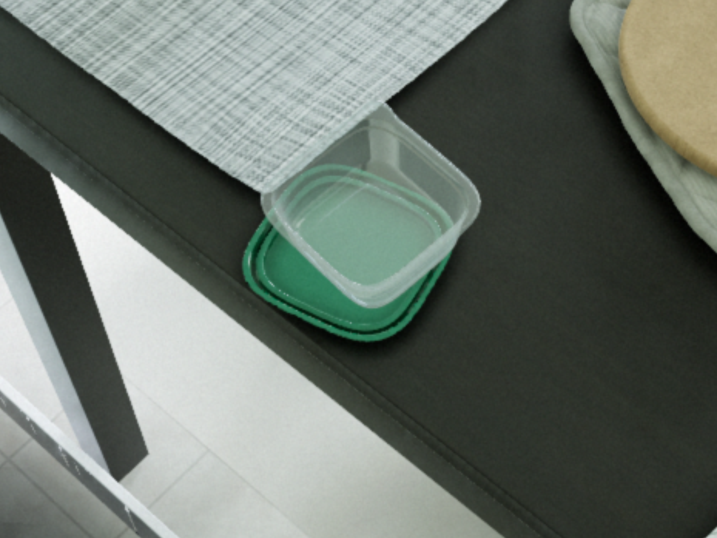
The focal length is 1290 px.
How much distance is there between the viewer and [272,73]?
0.720 m

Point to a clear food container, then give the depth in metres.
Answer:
[400,190], 0.670 metres

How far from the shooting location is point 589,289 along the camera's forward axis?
0.647m

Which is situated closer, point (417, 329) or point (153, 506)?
point (417, 329)

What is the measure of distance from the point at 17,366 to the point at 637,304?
98.3 centimetres

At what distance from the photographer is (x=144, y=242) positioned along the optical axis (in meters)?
0.768

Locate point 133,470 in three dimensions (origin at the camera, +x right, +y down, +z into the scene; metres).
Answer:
(-0.245, 0.220, 1.395)

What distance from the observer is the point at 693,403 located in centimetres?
61.2

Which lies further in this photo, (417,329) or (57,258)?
(57,258)

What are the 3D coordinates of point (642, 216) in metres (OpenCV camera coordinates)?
(0.148, -0.027, 0.671)

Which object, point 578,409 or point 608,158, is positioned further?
point 608,158

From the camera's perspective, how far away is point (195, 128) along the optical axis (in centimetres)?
69.7

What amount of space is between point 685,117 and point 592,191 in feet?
0.199

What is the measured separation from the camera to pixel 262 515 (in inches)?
53.78

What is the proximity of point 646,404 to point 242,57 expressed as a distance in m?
0.297

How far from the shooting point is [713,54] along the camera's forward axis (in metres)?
0.697

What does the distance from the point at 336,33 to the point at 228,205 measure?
131 mm

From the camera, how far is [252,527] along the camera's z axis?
1359 millimetres
